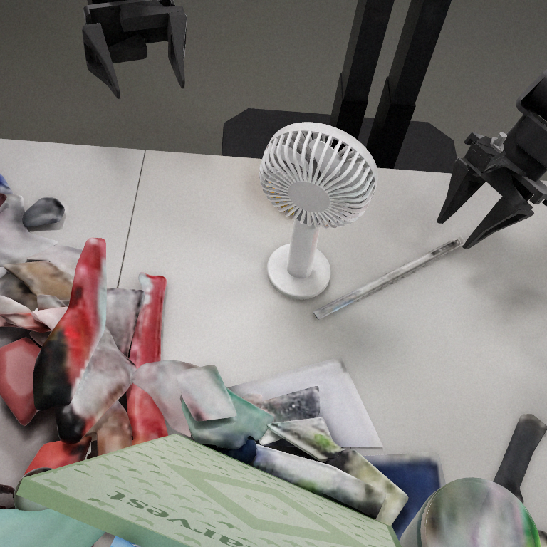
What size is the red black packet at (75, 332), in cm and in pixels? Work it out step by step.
Actual size ≈ 14.8 cm
Endpoints: (42, 410), (106, 261)
Apparent size = √((106 - 42)² + (410 - 261)²) = 162 px
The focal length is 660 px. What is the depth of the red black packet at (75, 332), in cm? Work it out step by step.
Distance from the camera = focal length · actual size / apparent size = 660 · 14.8 / 162 = 60.3 cm
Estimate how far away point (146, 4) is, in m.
0.750
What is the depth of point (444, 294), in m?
0.753
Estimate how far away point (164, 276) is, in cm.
73.1
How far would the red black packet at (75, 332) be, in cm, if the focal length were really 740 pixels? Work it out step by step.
Distance from the camera = focal length · actual size / apparent size = 740 · 14.8 / 162 = 67.6 cm
